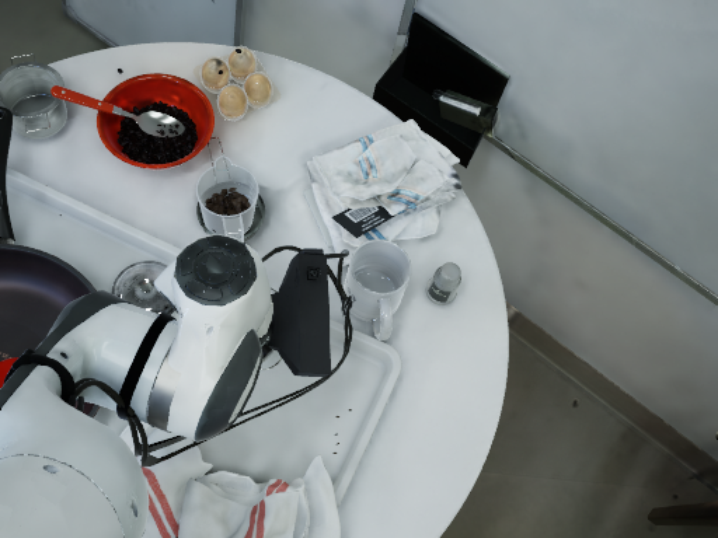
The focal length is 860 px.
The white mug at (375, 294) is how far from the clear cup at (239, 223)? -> My estimate is 0.21 m.
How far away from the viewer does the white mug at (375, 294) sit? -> That's 1.10 m.
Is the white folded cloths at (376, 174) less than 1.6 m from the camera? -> yes
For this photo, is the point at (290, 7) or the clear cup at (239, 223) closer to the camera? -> The clear cup at (239, 223) is closer.
